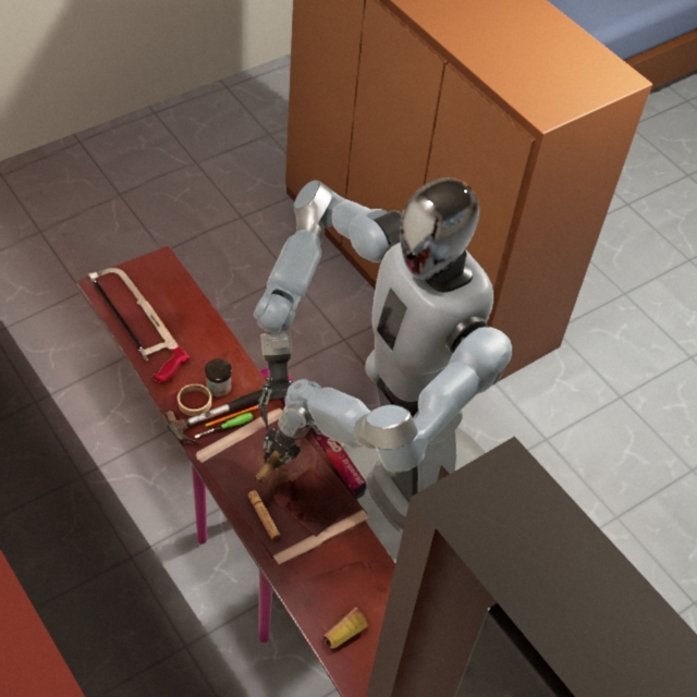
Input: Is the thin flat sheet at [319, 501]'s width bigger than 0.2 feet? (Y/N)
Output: Y
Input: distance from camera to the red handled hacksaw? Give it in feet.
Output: 10.2 feet
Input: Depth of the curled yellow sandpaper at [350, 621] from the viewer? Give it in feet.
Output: 8.8 feet
